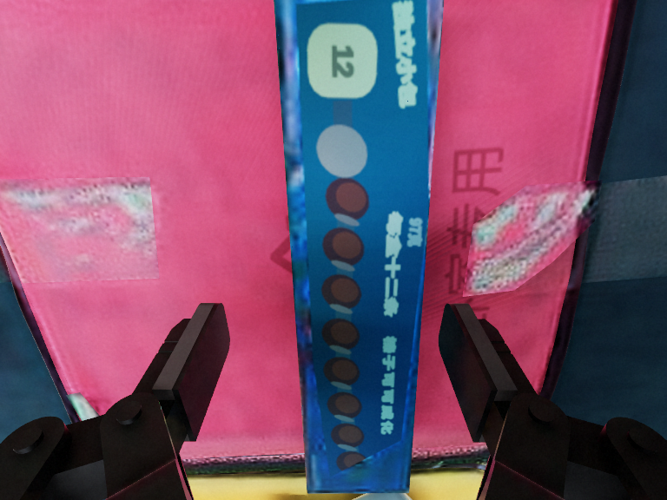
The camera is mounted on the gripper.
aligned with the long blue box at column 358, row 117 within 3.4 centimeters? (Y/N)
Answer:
N.
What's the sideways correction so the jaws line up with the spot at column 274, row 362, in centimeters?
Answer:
left 3.5
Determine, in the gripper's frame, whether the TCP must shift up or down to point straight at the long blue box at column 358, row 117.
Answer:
up
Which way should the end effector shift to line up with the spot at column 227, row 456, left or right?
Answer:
left
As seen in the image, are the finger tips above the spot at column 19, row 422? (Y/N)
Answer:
Y.
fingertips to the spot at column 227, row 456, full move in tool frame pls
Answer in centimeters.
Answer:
left 7.1, down 14.7, forward 3.2
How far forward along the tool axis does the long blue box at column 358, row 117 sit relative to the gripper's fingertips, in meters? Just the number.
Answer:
0.018
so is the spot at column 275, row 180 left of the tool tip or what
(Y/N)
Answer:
Y.
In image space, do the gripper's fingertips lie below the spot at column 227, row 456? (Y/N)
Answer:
N.
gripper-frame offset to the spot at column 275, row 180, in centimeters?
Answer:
left 2.8, up 3.2, forward 6.2
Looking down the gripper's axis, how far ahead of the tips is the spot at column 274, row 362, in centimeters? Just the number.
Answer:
4.4
